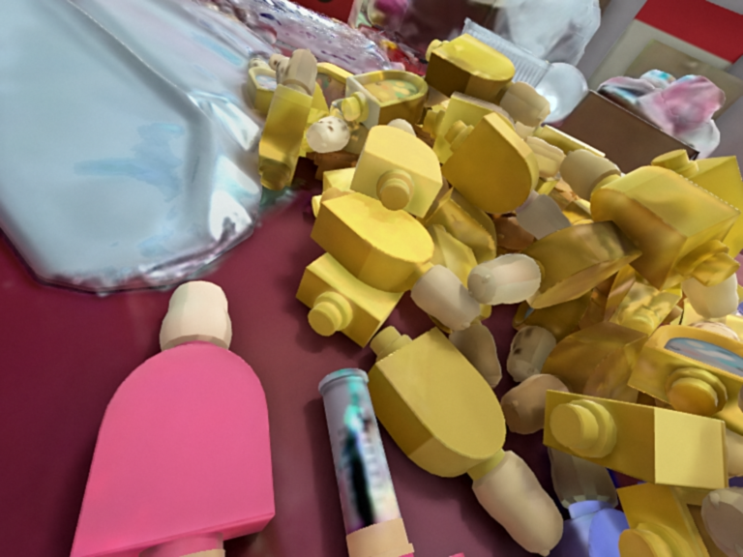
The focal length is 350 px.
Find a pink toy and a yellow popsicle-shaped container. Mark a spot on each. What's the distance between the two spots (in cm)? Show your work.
Pink toy: pixel (189, 421), depth ≈ 11.4 cm
Yellow popsicle-shaped container: pixel (423, 369), depth ≈ 16.7 cm
Difference across the image ≈ 8.6 cm
Depth difference = 16.7 - 11.4 = 5.3 cm
Distance = √(difference across the image² + depth difference²) = √(8.6² + 5.3²) = 10.1 cm
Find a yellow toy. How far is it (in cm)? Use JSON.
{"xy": [695, 222], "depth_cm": 16.3}
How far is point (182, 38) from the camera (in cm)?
36.4
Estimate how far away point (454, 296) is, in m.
0.18
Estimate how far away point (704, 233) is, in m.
0.16
